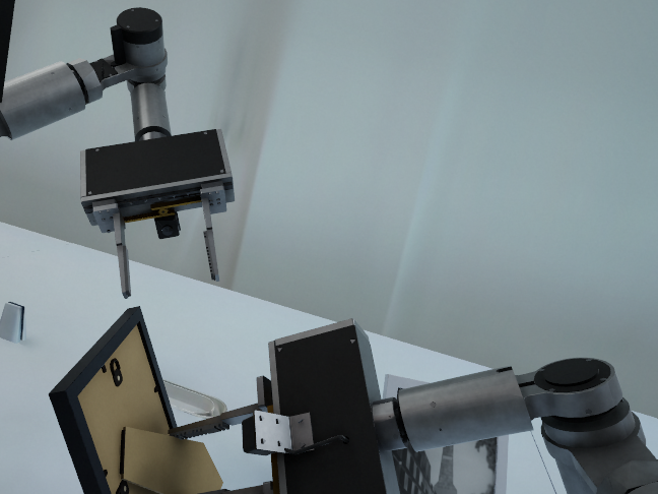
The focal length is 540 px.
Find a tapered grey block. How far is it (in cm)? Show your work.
Pixel: (13, 332)
Edge pixels: (9, 341), (20, 304)
Apparent span = √((20 - 9)² + (341 - 304)²) = 39 px
Real span ≈ 6.4 cm
Depth = focal length × real span / apparent span = 540 × 6.4 / 39 = 88.6 cm
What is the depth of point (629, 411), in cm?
34.0
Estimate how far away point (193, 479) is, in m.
0.469
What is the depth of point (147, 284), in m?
1.352
